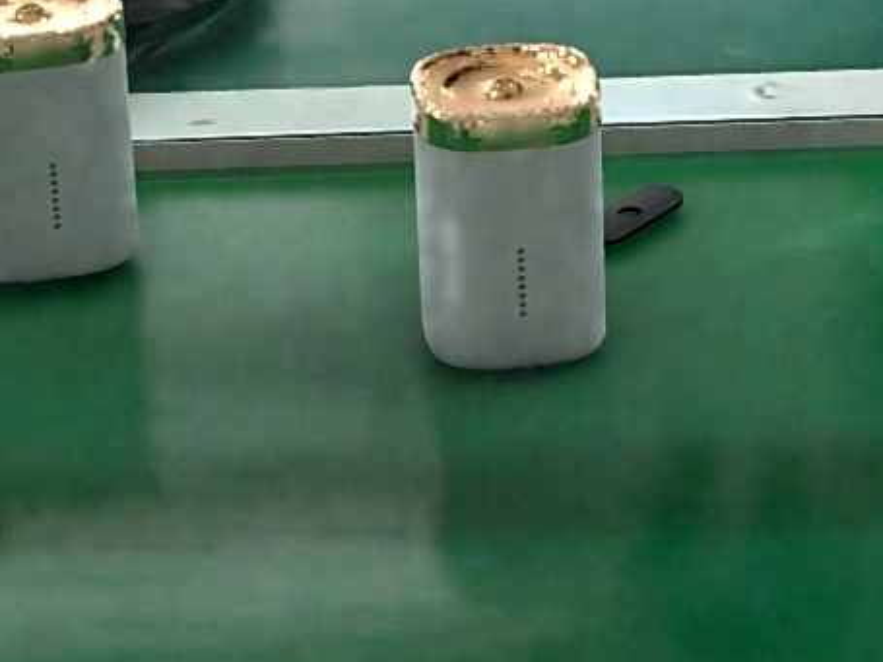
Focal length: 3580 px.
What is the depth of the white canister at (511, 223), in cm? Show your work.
Actual size ≈ 8.7 cm
Edge pixels: (502, 44), (520, 368)
Size in pixels = √((520 − 502)² + (368 − 44)²) = 324 px
Depth = focal length × actual size ÷ size in pixels = 3580 × 8.7 ÷ 324 = 96.1 cm
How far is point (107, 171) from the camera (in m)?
0.996
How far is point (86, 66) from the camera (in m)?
0.982
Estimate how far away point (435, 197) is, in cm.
93.9
